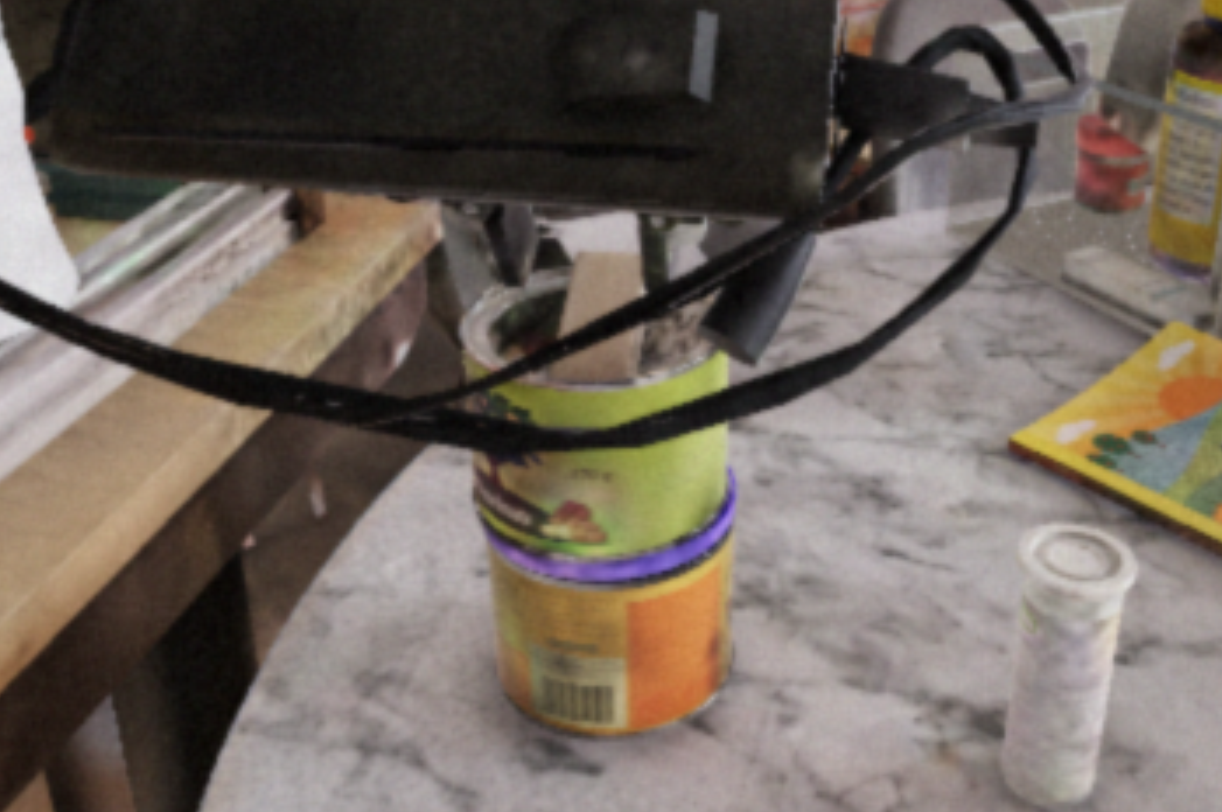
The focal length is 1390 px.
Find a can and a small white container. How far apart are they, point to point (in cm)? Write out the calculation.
Can: pixel (653, 680), depth ≈ 45.4 cm
Small white container: pixel (1048, 677), depth ≈ 41.5 cm
Offset in the image plane ≈ 12.0 cm
Depth offset = 45.4 - 41.5 = 3.9 cm
Total distance = √(offset in the image plane² + depth offset²) = √(12.0² + 3.9²) = 12.6 cm
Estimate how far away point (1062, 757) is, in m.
0.424
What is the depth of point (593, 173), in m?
0.238
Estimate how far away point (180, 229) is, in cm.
84.4
